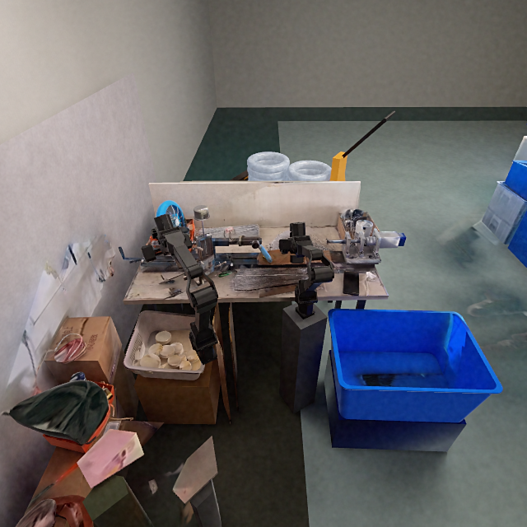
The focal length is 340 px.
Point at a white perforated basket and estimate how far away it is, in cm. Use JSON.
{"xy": [137, 350], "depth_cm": 159.8}
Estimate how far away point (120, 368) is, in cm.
165.8
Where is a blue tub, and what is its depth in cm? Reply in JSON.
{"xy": [418, 382], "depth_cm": 168.3}
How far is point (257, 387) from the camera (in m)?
1.97
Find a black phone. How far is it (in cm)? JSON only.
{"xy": [353, 280], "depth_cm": 165.1}
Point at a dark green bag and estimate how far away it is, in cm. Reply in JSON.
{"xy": [59, 403], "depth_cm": 118.2}
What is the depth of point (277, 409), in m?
1.86
